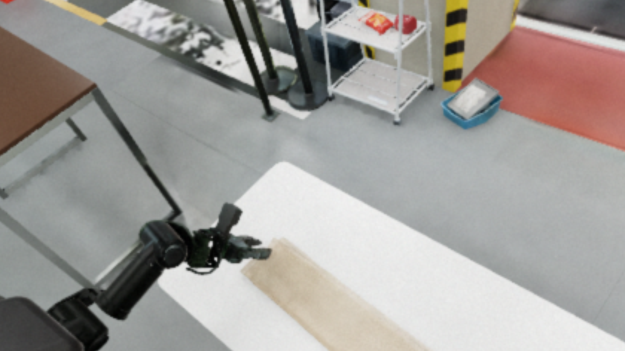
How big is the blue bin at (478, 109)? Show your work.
Real span ≈ 30.3 cm
Edges: (451, 120), (495, 89)
Span in the image = sqrt((495 - 451)^2 + (120 - 89)^2) = 54 px
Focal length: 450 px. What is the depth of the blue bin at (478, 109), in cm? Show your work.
Depth = focal length * real span / span in the image = 450 * 30.3 / 54 = 252.5 cm
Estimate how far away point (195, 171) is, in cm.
281.1
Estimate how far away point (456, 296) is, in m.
1.194
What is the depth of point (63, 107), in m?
1.856
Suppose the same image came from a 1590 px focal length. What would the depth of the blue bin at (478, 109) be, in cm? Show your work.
Depth = focal length * real span / span in the image = 1590 * 30.3 / 54 = 892.2 cm
